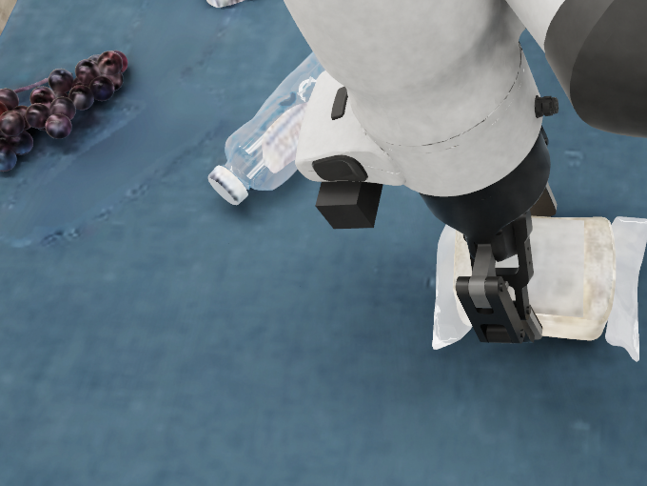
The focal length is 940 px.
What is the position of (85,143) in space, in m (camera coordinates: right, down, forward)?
(-0.203, -0.085, 0.803)

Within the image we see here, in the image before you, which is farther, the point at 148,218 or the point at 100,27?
the point at 100,27

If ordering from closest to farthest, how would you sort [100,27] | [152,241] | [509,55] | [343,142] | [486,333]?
[509,55] < [343,142] < [486,333] < [152,241] < [100,27]

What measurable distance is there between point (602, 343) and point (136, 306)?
1.108ft

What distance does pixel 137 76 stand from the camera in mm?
829

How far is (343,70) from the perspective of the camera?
0.409 m

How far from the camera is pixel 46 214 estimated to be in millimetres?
773

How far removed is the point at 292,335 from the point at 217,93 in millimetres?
242

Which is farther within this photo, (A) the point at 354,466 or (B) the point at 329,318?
(B) the point at 329,318

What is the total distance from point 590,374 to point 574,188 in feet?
0.468

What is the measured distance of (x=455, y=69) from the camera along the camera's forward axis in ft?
1.333

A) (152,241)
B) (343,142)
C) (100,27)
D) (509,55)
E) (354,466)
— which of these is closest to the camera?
(509,55)

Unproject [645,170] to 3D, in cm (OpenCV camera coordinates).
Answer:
(23.1, -5.2, 66.9)

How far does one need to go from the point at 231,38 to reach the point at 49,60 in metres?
0.176

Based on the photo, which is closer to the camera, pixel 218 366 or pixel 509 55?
pixel 509 55

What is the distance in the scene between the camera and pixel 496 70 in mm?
427

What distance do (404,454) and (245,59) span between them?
0.377m

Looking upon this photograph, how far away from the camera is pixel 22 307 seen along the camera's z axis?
0.732 m

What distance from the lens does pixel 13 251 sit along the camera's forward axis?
76.2 cm

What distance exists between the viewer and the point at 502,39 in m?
0.428

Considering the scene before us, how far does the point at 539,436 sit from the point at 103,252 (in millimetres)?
362

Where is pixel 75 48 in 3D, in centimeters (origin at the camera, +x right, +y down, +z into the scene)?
(-22.8, -17.9, 86.5)

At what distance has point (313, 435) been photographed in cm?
62.7
